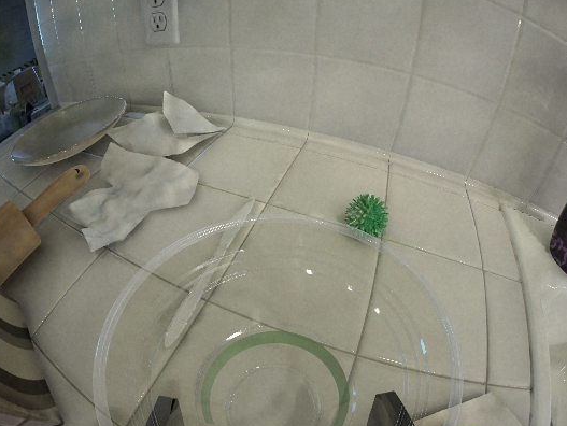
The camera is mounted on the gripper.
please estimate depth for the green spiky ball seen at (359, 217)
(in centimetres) ~21.9 centimetres.
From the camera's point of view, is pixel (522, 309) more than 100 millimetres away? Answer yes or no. Yes.
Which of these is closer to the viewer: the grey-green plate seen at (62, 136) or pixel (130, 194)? Pixel (130, 194).
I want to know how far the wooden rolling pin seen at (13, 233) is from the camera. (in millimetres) ~154 millimetres.
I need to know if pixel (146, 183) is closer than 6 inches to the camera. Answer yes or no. No.
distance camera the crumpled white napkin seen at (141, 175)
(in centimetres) ~26.4 centimetres.
